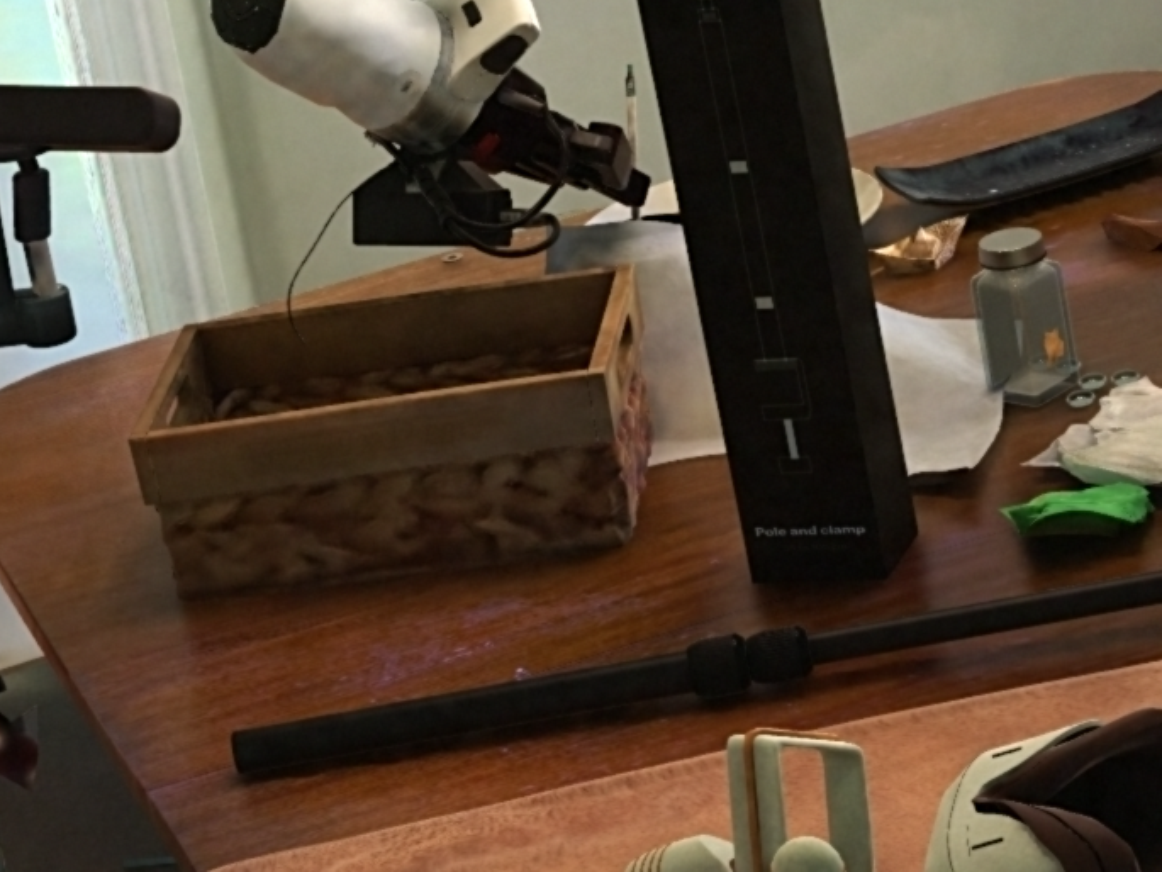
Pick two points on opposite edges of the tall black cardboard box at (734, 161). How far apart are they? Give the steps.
Real span ~ 10.4 cm
Edges: (672, 172), (846, 142)
Span in the image = sqrt((846 - 672)**2 + (172 - 142)**2) = 177 px
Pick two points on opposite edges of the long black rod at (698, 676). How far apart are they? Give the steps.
Real span ~ 3.1 cm
Edges: (693, 643), (702, 697)
Span in the image = sqrt((702 - 693)**2 + (697 - 643)**2) = 55 px
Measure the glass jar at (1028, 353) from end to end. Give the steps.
Real span ~ 8.9 cm
Edges: (1015, 270), (1037, 406)
Span in the image = sqrt((1037 - 1015)**2 + (406 - 270)**2) = 138 px
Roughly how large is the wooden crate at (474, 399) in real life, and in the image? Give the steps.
Real span ~ 32.3 cm
Edges: (137, 473), (647, 402)
Span in the image = sqrt((647 - 137)**2 + (473 - 402)**2) = 515 px
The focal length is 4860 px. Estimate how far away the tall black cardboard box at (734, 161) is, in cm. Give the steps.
Depth = focal length * real span / span in the image = 4860 * 10.4 / 177 = 285.6 cm
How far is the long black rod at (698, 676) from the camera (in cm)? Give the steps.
Depth = focal length * real span / span in the image = 4860 * 3.1 / 55 = 273.9 cm
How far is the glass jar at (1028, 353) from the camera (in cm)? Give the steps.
Depth = focal length * real span / span in the image = 4860 * 8.9 / 138 = 313.4 cm
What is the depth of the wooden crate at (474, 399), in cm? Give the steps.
Depth = focal length * real span / span in the image = 4860 * 32.3 / 515 = 304.8 cm
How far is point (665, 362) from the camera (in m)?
3.146
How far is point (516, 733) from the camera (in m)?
2.754
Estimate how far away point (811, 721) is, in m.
2.695
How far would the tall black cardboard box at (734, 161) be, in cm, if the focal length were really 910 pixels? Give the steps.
Depth = focal length * real span / span in the image = 910 * 10.4 / 177 = 53.5 cm
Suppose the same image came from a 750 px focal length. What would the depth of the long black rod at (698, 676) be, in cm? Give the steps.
Depth = focal length * real span / span in the image = 750 * 3.1 / 55 = 42.3 cm
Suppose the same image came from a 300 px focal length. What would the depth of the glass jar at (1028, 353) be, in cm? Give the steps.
Depth = focal length * real span / span in the image = 300 * 8.9 / 138 = 19.3 cm
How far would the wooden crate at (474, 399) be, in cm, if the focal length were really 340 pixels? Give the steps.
Depth = focal length * real span / span in the image = 340 * 32.3 / 515 = 21.3 cm
